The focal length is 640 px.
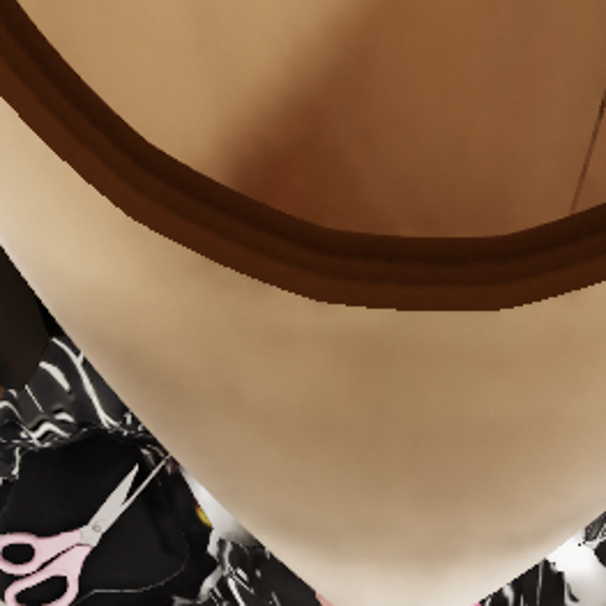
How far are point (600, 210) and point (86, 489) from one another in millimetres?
500

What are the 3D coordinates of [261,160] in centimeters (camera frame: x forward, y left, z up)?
(10.4, 0.7, 2.3)

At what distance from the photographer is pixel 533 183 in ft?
0.354

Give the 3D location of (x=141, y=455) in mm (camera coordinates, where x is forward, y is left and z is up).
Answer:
(470, 121, -117)

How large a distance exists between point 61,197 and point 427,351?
12 mm

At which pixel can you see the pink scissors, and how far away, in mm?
(72, 563), 451 mm

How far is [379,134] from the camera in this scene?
11.0cm

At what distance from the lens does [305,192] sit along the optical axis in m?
0.117

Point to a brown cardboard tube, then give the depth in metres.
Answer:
[455,81], 0.097 metres

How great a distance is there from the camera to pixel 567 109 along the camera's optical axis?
9.0 cm

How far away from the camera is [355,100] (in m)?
0.102

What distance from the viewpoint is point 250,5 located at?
3.16 inches

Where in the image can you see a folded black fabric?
(95, 466)

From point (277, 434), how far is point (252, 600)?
508mm

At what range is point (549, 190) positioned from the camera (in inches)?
4.17

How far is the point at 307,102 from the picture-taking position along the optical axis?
100mm
